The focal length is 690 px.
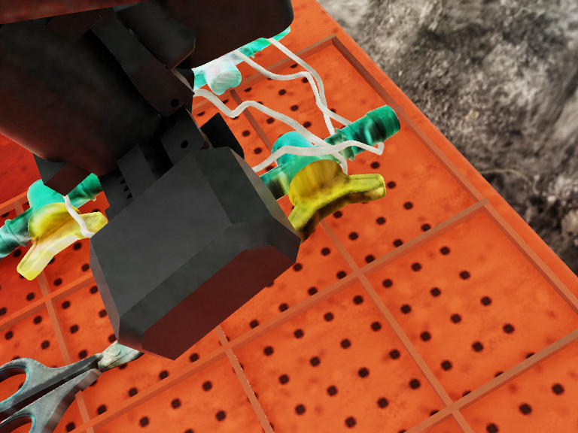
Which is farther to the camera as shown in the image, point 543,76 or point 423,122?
point 543,76

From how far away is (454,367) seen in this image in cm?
29.6

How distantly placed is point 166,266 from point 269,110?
11.4cm

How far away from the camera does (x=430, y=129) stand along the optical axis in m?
0.372

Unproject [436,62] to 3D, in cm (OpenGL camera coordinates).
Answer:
(14.5, 15.1, -67.7)

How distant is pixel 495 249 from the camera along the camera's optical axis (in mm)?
324

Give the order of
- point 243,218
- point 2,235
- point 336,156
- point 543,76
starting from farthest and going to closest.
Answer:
1. point 543,76
2. point 2,235
3. point 336,156
4. point 243,218

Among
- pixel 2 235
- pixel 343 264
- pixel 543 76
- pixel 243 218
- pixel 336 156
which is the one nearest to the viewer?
pixel 243 218

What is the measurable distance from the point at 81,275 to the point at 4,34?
7.65 inches

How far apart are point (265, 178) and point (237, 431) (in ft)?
0.373

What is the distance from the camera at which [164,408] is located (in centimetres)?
31.2

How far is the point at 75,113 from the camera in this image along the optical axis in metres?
0.217

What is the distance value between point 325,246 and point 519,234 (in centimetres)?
9.3

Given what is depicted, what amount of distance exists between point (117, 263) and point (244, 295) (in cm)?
4.0

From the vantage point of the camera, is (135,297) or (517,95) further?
(517,95)

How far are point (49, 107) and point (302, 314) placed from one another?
160 millimetres

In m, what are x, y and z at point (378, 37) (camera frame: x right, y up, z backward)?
(0.094, 0.188, -0.724)

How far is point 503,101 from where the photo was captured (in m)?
0.621

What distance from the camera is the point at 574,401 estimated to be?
0.912 ft

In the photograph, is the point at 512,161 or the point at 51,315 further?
the point at 512,161

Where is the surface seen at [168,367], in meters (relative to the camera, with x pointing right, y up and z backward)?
(-0.057, -0.071, -0.323)

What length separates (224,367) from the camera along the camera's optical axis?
318 mm

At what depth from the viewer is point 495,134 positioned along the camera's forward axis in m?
0.620
